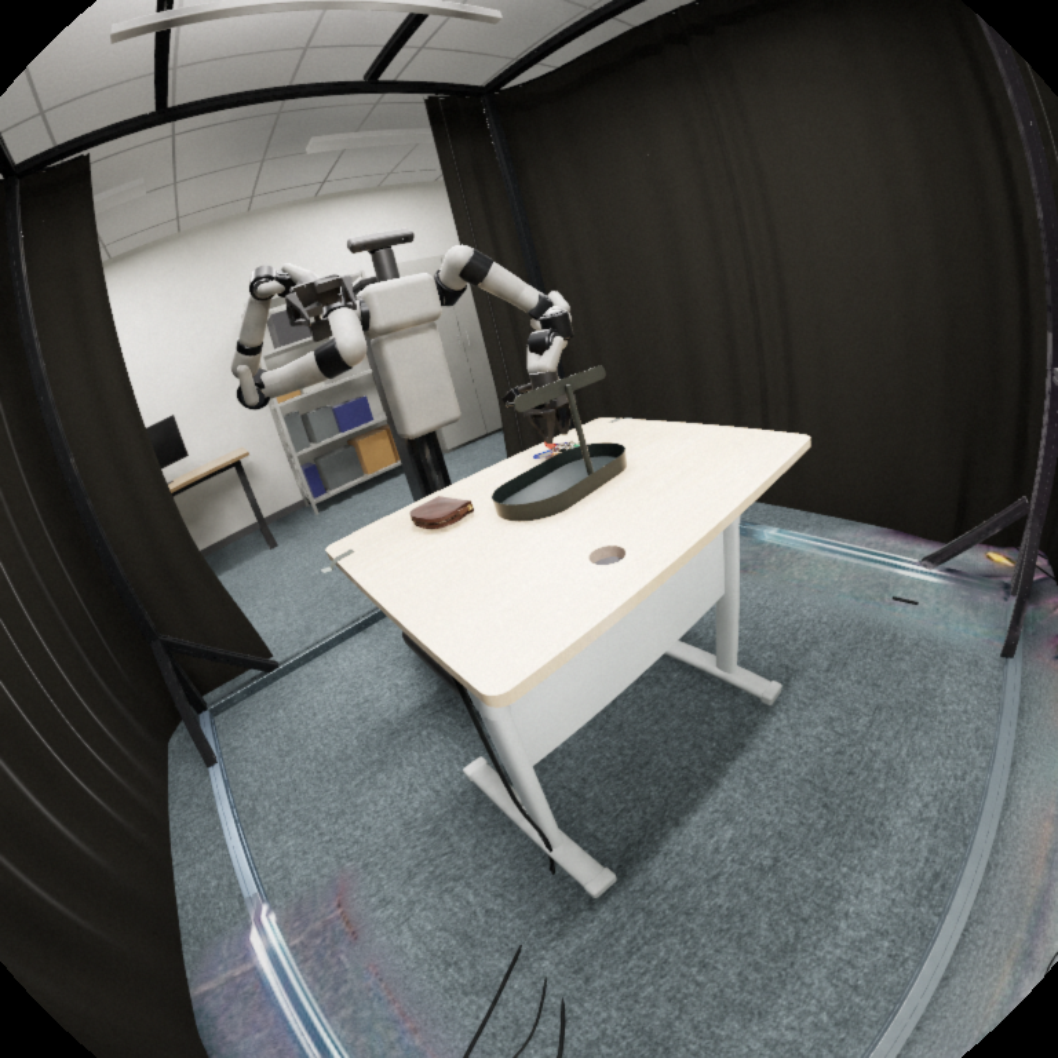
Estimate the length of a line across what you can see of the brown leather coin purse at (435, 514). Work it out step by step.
Physical span ≈ 9.9 cm
Edges: (416, 524), (465, 500)
Span in pixels = √((465 - 416)² + (524 - 500)²) = 55 px
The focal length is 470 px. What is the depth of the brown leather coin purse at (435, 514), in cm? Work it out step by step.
Depth = focal length · physical span / span in pixels = 470 · 9.9 / 55 = 84.6 cm
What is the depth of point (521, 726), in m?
0.722
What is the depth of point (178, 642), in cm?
138.0
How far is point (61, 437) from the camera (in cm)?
98.2
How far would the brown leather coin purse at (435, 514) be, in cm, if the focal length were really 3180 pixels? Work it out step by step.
Depth = focal length · physical span / span in pixels = 3180 · 9.9 / 55 = 572.4 cm
